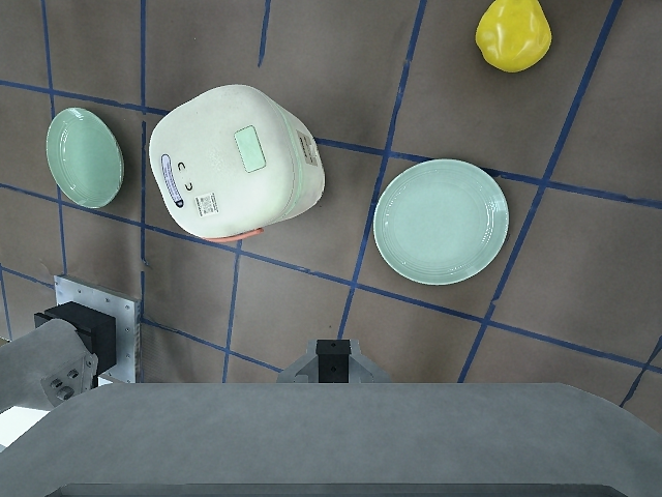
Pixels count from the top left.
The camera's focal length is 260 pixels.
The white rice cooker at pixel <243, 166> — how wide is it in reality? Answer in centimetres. Just about 20.5 cm.
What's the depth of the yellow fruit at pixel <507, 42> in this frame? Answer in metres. Roughly 0.323 m.
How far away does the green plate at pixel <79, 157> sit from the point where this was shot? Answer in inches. 22.2 in.
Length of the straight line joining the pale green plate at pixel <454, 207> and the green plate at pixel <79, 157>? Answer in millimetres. They're about 775 mm apart.
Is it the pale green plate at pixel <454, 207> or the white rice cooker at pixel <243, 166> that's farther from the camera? It's the pale green plate.
